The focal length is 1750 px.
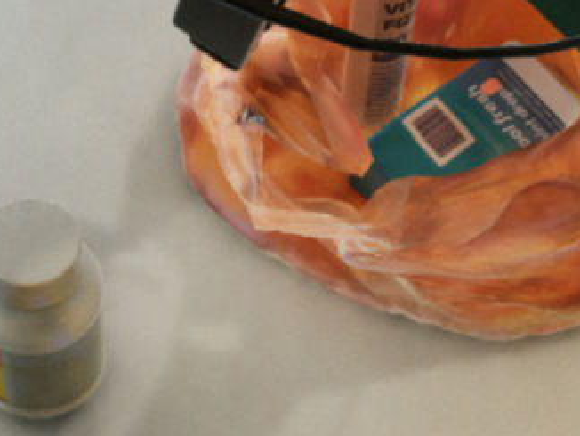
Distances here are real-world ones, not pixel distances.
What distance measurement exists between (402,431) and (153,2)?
25.5 centimetres

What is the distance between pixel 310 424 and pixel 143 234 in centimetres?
11.7

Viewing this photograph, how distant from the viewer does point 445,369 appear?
74.7cm

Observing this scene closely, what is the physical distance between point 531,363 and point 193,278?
0.490 ft

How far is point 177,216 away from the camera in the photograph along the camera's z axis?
78.2cm

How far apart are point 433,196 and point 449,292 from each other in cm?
7.1

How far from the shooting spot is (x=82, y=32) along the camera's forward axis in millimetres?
837

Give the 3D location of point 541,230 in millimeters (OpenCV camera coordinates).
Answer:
(101, 5, 709)

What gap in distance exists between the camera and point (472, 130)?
0.773 m

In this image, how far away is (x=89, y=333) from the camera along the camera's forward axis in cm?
68.4

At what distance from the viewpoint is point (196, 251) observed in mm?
772

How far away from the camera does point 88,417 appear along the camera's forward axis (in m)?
0.722

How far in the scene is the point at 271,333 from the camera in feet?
2.464

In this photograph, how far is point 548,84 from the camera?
0.791 meters

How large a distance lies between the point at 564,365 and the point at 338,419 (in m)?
0.101

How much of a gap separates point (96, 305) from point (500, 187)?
0.161 metres

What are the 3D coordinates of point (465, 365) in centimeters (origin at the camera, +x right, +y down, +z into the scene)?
(7.4, 6.3, 74.9)

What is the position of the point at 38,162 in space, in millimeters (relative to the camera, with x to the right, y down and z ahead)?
(-114, -25, 793)
